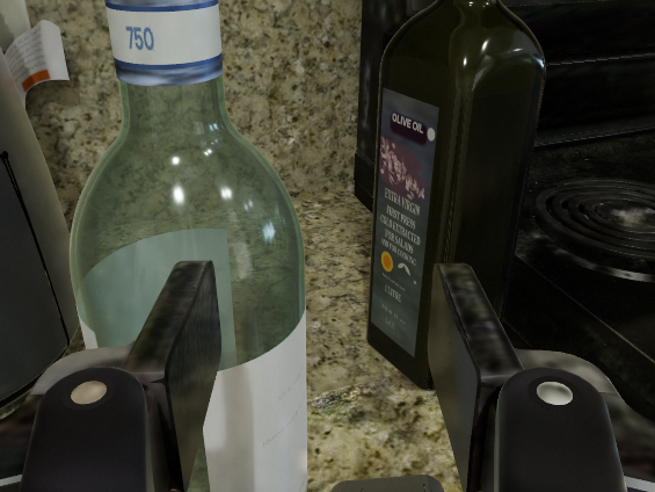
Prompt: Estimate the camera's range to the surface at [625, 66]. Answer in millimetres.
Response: roughly 661 mm

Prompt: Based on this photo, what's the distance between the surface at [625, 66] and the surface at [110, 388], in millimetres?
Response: roughly 714 mm

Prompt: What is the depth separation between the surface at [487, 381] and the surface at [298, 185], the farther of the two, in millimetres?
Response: roughly 594 mm

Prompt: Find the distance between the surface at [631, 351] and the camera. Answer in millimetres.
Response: roughly 369 mm

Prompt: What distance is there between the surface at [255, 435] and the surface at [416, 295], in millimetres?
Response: roughly 203 mm

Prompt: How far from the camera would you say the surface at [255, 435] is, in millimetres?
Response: roughly 202 mm

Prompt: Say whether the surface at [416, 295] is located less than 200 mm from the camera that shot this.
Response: no

